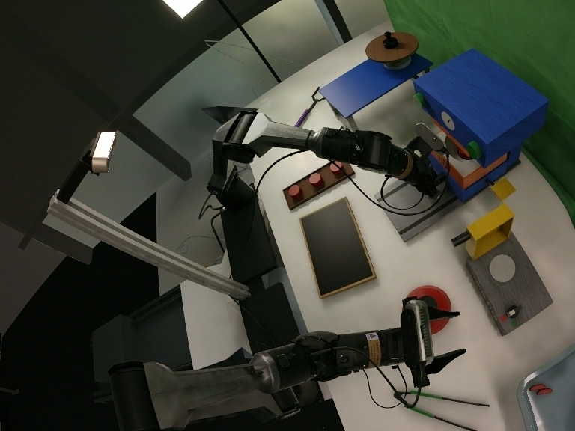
camera distance: the black rectangular board at (x=335, y=271) less than the grey box station at (x=513, y=298)? No.
The green cloth at (x=570, y=208) from the machine at (x=489, y=126), distance, in cm? About 33 centimeters.
Is the distance from the camera to the machine at (x=489, y=126) smaller than the distance from the camera to the disc at (x=390, y=55)? Yes.
Can you tell how far the green cloth at (x=570, y=208) is from the camera, in cm? About 43 centimeters.
distance from the spot at pixel (x=443, y=58) to the disc at (x=390, y=55), in cm? About 20 centimeters.
Distance from camera: which is greater, the spot at pixel (x=69, y=175) or the spot at pixel (x=122, y=341)? The spot at pixel (x=122, y=341).
Distance of the black rectangular board at (x=335, y=271) relative to the grey box station at (x=513, y=298), in cm? About 40 centimeters.
